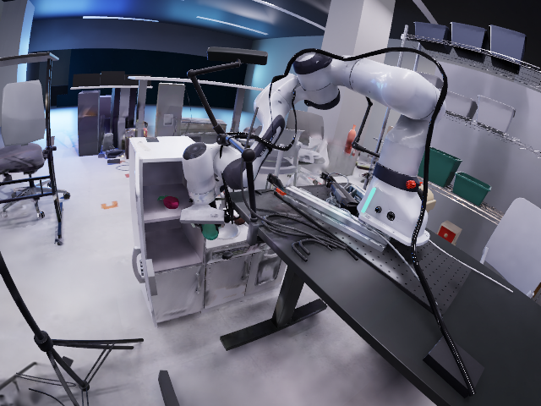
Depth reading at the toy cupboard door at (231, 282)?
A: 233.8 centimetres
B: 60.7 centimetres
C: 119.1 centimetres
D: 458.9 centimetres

C

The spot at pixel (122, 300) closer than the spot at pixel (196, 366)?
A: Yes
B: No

B

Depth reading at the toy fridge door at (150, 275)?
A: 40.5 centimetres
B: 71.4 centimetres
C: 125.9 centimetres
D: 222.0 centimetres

B

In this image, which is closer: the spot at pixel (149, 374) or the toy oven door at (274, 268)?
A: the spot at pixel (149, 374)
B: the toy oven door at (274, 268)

A

